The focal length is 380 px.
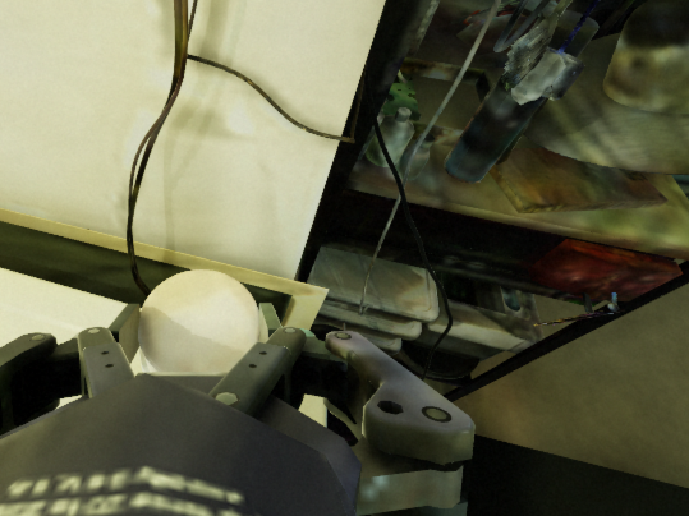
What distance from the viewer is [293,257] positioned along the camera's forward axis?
1.532ft

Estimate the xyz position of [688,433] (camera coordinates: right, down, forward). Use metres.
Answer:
(1.026, 0.569, 1.746)

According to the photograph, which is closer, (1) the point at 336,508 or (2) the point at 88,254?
(1) the point at 336,508

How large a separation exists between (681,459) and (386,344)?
1080 millimetres

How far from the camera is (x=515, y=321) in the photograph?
1.20 metres

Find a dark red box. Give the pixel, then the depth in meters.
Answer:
(555, 270), 0.827 meters

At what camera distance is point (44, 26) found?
0.780 feet

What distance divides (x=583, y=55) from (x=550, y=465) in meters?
1.23

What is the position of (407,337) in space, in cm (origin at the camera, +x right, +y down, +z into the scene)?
(11.6, 20.7, 112.5)

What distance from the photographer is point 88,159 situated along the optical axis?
34.7 cm

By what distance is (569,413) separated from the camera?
165.4cm

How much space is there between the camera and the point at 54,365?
0.353 ft

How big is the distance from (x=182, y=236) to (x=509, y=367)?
3.313 feet

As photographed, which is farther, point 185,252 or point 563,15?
point 563,15

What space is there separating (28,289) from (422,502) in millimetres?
455

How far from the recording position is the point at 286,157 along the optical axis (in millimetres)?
347

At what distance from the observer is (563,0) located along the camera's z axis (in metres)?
0.45

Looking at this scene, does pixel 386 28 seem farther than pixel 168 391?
Yes
